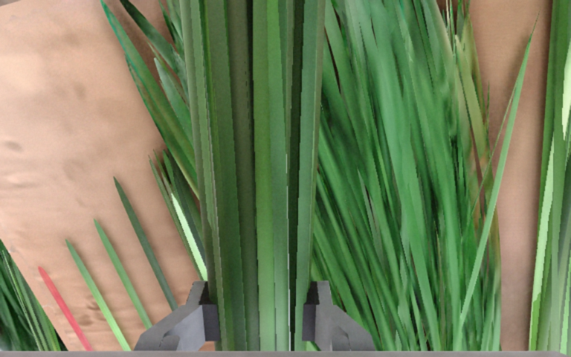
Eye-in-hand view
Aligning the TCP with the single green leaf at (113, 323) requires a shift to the left.
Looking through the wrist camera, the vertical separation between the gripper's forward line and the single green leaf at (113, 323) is 10.1 cm down.
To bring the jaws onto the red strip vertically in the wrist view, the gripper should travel 10.0 cm down.
